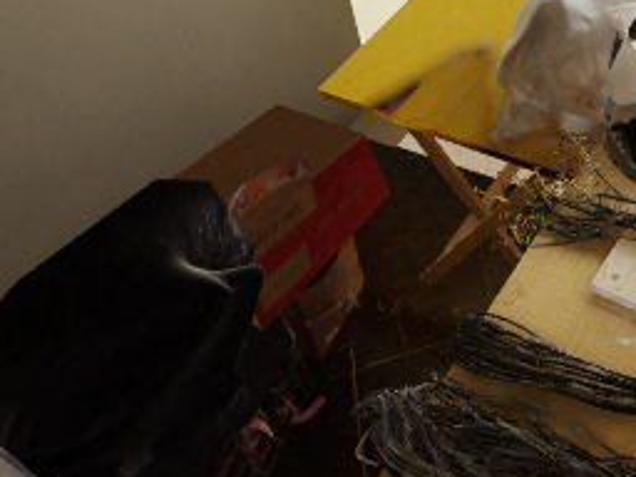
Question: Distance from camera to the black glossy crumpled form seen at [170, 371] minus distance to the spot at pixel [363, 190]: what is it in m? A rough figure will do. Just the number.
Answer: -0.6

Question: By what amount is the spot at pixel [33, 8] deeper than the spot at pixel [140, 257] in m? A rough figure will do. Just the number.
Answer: 0.4

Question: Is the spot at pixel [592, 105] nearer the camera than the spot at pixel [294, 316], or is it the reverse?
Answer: spot at pixel [592, 105]

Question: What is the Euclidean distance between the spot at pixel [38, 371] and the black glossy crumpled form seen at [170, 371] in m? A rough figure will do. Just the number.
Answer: 0.2

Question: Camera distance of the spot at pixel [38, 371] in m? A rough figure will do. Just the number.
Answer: 1.5

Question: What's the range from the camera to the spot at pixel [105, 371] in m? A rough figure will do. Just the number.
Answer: 1.5

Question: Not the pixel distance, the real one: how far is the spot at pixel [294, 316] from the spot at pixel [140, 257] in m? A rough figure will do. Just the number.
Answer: 0.7

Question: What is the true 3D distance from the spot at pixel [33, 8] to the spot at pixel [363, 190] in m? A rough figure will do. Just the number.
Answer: 0.9

